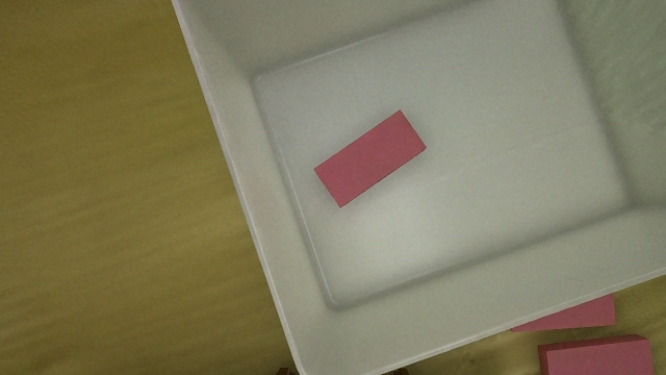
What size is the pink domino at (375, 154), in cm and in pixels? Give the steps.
Real size ≈ 4.5 cm
Endpoints: (326, 188), (413, 129)
Apparent size = sqrt((413 - 326)^2 + (188 - 129)^2) = 105 px
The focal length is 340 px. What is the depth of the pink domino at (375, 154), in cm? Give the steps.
Depth = focal length * real size / apparent size = 340 * 4.5 / 105 = 14.6 cm
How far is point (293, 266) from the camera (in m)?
0.11
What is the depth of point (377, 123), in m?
0.15
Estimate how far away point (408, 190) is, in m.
0.15
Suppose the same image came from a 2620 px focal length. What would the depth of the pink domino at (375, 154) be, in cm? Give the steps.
Depth = focal length * real size / apparent size = 2620 * 4.5 / 105 = 112.3 cm
